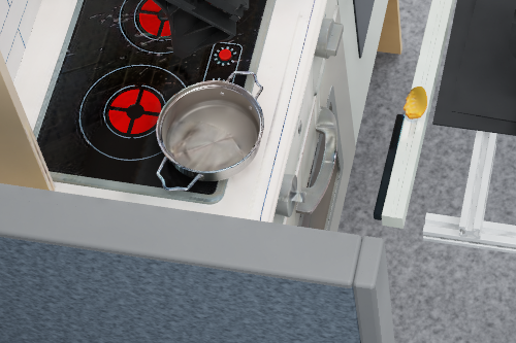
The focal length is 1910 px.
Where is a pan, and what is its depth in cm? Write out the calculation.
Position in the image: (224, 131)
Opposite edges: (155, 132), (263, 129)
Size in the image = sqrt((263 - 155)^2 + (132 - 129)^2) = 108 px
True size: about 10.1 cm
Depth = focal length * true size / size in the image = 1910 * 10.1 / 108 = 178.6 cm
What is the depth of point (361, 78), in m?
2.292
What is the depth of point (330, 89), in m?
2.052
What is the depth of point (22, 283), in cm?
158.5
